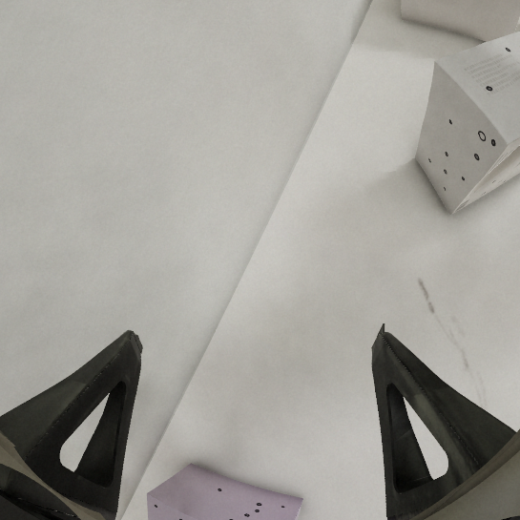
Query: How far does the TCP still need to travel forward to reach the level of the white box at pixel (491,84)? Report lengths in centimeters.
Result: 8.6 cm forward.
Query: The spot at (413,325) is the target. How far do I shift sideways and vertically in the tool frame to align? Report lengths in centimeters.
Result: You'd move 14.1 cm right and 9.7 cm down.
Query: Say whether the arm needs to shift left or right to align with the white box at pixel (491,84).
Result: I'd say right.
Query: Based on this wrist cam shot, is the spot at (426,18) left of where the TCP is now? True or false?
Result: False
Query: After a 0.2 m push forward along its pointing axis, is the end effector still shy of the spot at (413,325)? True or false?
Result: False
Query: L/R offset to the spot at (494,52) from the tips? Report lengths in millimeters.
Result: It's 157 mm right.
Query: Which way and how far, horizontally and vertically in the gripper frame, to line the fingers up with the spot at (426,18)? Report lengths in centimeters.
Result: It's 22.5 cm right and 21.2 cm up.
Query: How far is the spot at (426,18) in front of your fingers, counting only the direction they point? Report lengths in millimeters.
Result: That'd be 323 mm.
